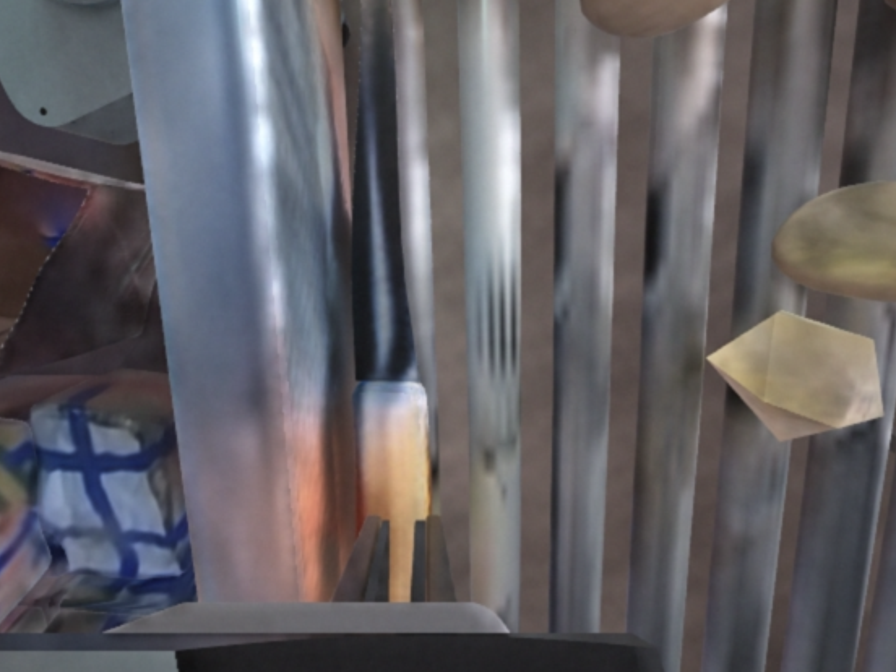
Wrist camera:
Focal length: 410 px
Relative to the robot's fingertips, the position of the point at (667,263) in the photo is higher.
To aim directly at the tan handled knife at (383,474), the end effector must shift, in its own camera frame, up.
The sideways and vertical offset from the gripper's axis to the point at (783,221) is 12.0 cm right and 10.0 cm up.
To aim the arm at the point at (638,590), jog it 8.8 cm right and 3.5 cm down.
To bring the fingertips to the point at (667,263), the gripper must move 8.7 cm right, 8.8 cm up and 1.8 cm forward.
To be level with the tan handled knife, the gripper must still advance 2.3 cm.
